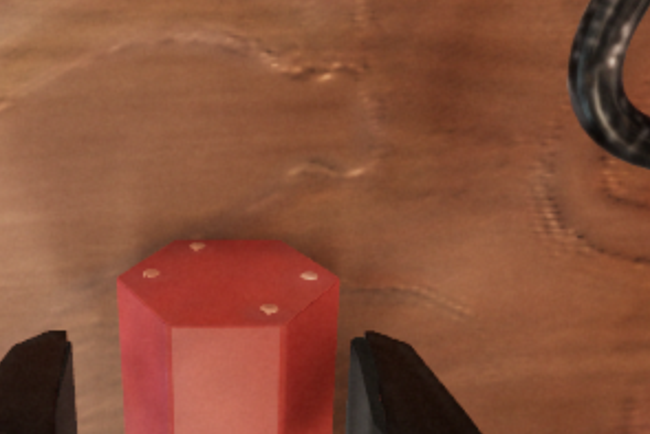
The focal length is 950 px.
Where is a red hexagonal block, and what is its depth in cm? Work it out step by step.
Location: (214, 415)
Edges: (121, 363), (334, 363)
Size in the image = 334 - 121 = 213 px
Physical size ~ 4.2 cm
Distance from the camera = focal length * physical size / size in the image = 950 * 4.2 / 213 = 18.7 cm
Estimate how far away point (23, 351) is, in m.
0.17
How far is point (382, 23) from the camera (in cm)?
18.1
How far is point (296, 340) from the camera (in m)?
0.17
